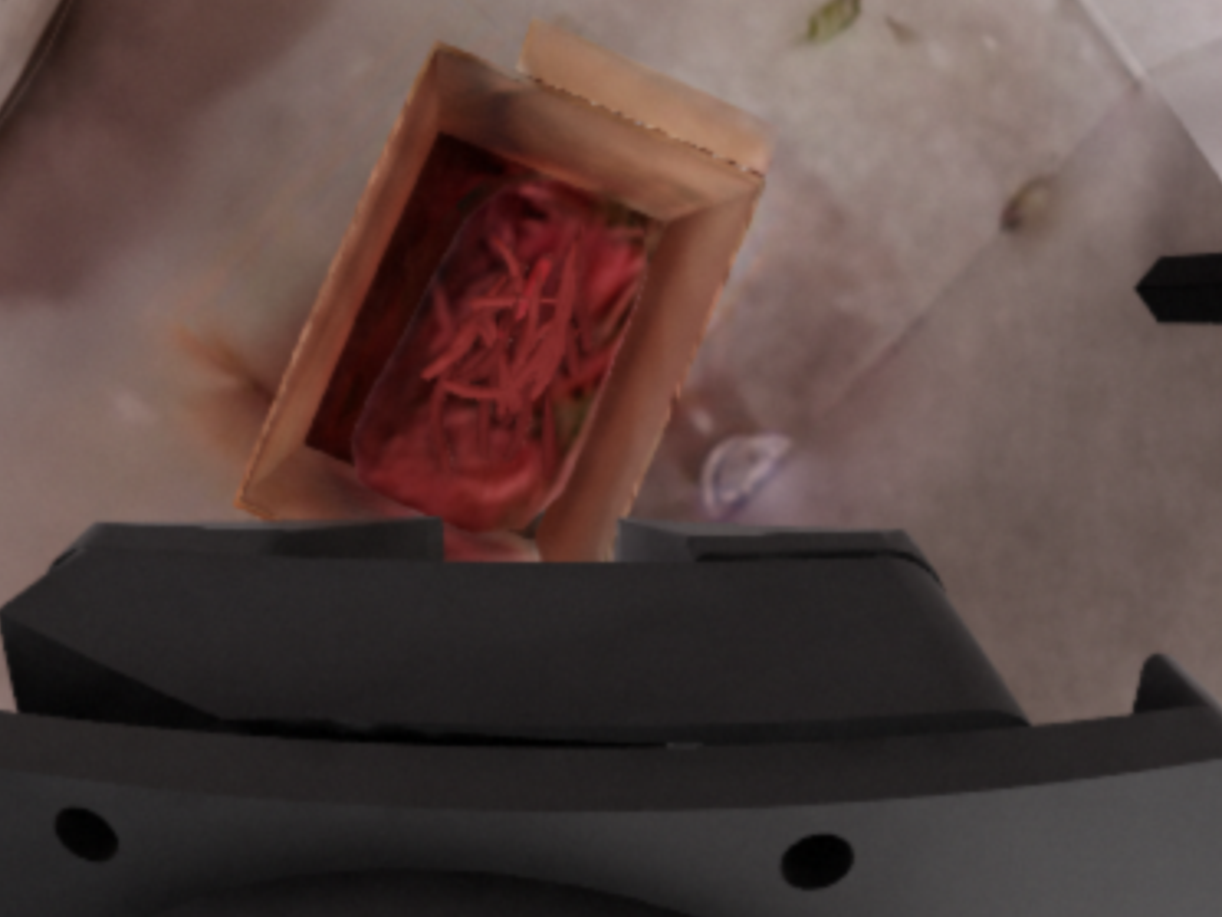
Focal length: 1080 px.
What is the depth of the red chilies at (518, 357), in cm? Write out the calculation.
True span ≈ 12.8 cm
Opposite edges: (417, 307), (601, 399)
Apparent span = √((601 - 417)² + (399 - 307)²) = 206 px
Depth = focal length × true span / apparent span = 1080 × 12.8 / 206 = 67.1 cm
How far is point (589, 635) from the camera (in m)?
0.071
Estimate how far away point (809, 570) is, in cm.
7.6
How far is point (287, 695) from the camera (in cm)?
6.6
